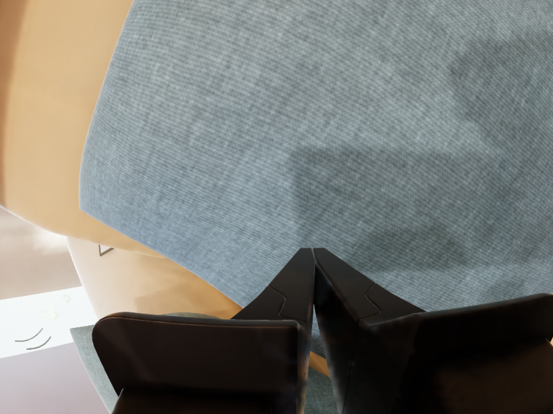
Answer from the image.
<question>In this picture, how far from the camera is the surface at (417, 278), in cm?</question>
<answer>Maybe 16.1 cm.</answer>
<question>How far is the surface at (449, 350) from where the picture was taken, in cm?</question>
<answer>3.8 cm.</answer>
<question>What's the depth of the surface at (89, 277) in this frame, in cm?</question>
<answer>50.8 cm from the camera.</answer>
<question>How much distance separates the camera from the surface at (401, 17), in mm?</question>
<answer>Somewhere near 113 mm.</answer>
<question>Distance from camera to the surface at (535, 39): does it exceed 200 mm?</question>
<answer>No</answer>
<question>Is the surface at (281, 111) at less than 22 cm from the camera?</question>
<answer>Yes</answer>
